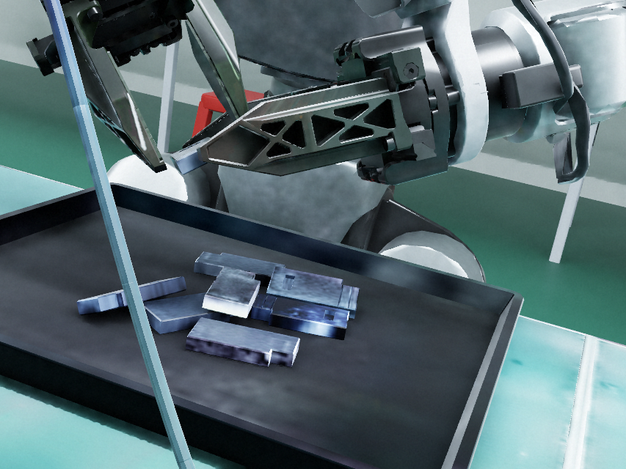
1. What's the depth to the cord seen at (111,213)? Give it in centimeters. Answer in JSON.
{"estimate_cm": 18.9}
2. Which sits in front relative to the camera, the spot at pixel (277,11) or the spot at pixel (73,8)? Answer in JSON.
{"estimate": "spot at pixel (73,8)"}
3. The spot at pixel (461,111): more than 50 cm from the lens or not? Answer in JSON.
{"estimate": false}
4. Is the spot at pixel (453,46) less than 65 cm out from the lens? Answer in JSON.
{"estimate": true}
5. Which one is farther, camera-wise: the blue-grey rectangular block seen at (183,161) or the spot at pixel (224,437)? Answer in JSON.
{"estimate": "blue-grey rectangular block seen at (183,161)"}
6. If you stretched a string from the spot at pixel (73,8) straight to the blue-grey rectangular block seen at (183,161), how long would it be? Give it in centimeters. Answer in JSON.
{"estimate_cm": 8.3}
